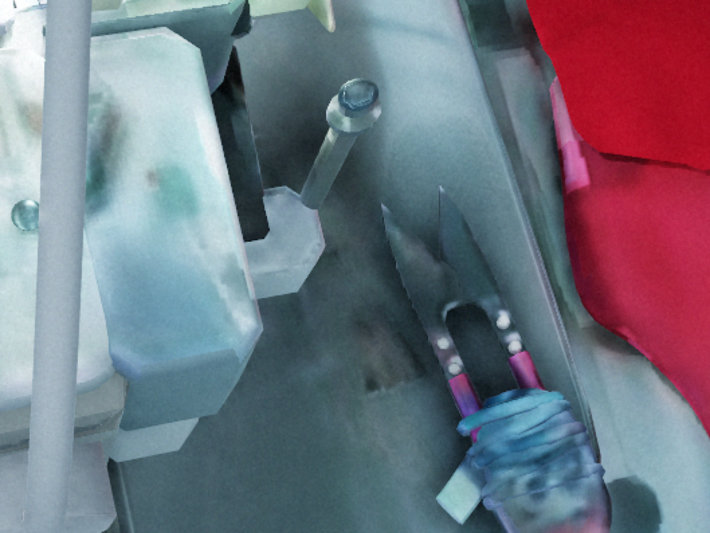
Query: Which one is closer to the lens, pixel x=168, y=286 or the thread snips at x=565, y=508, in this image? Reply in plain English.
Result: It's pixel x=168, y=286.
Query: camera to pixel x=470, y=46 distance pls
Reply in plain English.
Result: The camera is 22.3 inches from pixel x=470, y=46.
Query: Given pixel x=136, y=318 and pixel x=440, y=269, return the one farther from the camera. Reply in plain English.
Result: Pixel x=440, y=269 is further away.
